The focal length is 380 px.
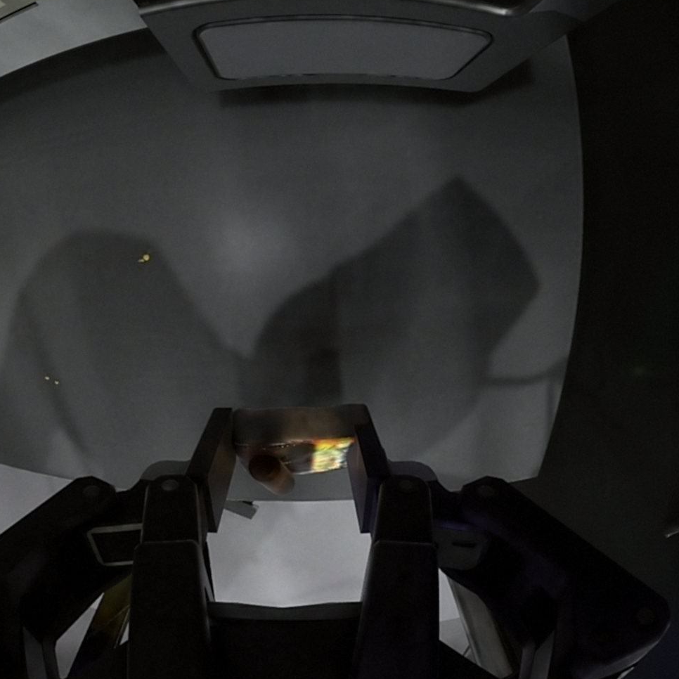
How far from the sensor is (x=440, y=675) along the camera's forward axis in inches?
1.61

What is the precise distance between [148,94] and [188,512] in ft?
0.50

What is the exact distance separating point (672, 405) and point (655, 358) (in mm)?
21

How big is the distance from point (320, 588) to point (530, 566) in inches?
64.63

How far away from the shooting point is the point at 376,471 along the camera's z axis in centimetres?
9.2

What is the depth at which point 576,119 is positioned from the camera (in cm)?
13.9

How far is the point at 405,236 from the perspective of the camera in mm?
148

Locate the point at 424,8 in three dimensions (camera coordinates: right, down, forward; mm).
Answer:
(21, -71, 59)

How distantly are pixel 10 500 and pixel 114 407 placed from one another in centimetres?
177.8

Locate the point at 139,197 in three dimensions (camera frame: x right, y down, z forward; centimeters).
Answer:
(-8.0, -5.7, 13.0)

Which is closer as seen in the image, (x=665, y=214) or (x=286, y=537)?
(x=665, y=214)

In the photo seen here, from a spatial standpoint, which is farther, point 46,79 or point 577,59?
point 577,59

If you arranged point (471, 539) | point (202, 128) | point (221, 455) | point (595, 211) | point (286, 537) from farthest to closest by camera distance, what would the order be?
1. point (286, 537)
2. point (595, 211)
3. point (202, 128)
4. point (221, 455)
5. point (471, 539)

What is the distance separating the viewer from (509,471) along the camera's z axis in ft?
0.62

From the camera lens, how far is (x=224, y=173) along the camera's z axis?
0.13m

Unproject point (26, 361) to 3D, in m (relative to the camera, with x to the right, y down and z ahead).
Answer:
(-0.155, 0.014, 0.143)

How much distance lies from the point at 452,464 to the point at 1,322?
0.795 feet

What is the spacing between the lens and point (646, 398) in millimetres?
122

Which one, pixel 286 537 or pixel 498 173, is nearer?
pixel 498 173

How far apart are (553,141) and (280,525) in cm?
135.3

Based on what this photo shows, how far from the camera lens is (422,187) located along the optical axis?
0.468 feet

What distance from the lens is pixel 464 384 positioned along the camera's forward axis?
17.0 centimetres

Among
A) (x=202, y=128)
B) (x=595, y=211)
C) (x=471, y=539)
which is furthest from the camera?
(x=595, y=211)
